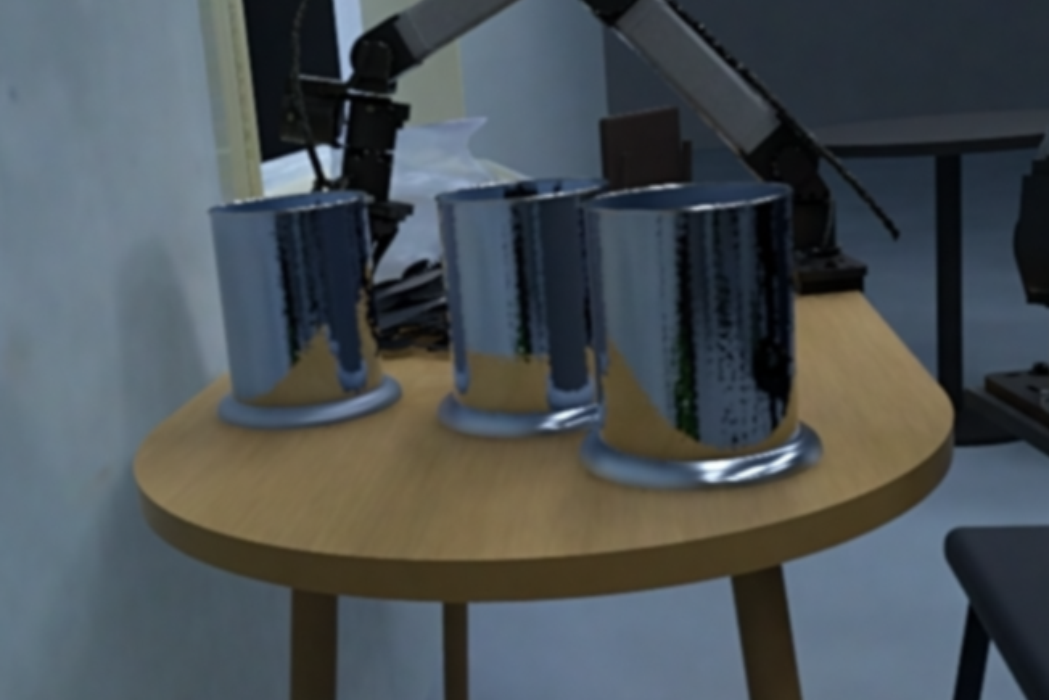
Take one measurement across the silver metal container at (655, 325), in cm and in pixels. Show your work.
True span ≈ 12.3 cm
Edge pixels: (592, 336), (796, 336)
Apparent span = 796 - 592 = 204 px
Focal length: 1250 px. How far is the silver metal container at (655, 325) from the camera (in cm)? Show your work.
Distance = focal length × true span / apparent span = 1250 × 12.3 / 204 = 75.4 cm
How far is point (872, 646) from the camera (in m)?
2.064
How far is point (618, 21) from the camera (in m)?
1.290
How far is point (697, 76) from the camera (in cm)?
129.8
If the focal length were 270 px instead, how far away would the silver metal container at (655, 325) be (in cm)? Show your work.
Distance = focal length × true span / apparent span = 270 × 12.3 / 204 = 16.3 cm
